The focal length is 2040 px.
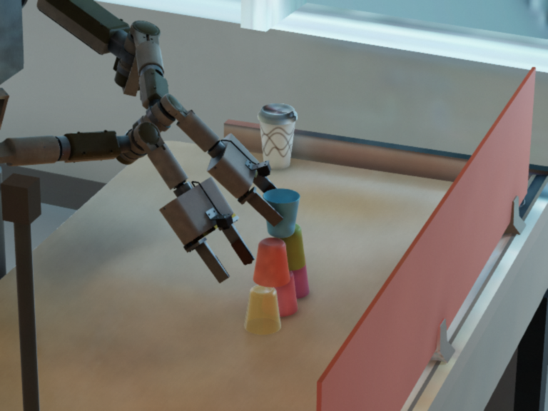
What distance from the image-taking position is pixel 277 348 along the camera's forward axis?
13.249 feet

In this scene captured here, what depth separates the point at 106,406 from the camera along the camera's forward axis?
3.818 metres

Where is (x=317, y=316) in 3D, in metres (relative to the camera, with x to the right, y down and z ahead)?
(0.090, 0.227, 4.168)

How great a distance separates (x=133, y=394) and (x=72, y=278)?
0.523 m

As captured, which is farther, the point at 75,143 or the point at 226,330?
the point at 226,330

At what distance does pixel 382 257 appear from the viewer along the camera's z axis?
443.2 cm

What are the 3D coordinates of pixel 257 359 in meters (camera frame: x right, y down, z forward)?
(-0.031, 0.301, 3.996)

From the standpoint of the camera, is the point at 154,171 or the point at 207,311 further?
the point at 154,171

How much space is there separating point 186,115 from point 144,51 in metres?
0.270

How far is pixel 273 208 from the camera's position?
4056mm

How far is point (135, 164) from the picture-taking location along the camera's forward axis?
16.038 feet

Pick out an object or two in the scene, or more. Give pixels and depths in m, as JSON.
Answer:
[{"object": "red plastic cup", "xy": [274, 266], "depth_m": 4.084}, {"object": "yellow plastic cup", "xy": [265, 305], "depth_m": 4.072}, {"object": "coffee cup", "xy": [282, 140], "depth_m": 4.838}]

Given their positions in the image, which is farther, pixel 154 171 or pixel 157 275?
pixel 154 171

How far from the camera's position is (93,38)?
4414 millimetres

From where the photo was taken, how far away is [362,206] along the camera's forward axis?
15.350 feet

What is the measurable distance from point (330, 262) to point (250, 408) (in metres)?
0.662

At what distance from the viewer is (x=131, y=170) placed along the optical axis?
4.856m

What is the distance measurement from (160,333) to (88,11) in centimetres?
77.7
